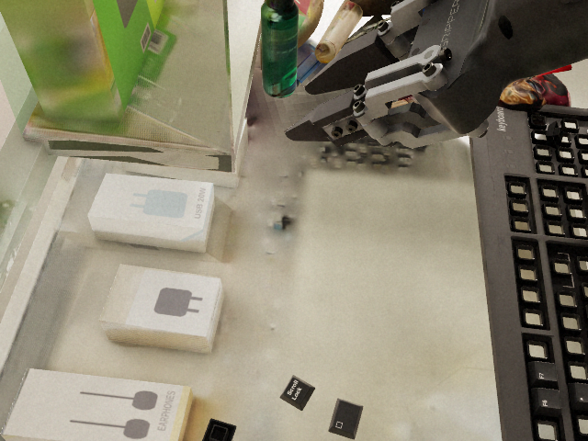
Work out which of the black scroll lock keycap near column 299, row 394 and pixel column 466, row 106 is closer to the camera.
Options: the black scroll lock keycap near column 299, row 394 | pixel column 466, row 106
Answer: pixel column 466, row 106
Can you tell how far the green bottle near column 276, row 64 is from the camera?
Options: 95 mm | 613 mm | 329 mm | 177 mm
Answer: 613 mm
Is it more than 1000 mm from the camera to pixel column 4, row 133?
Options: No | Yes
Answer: Yes
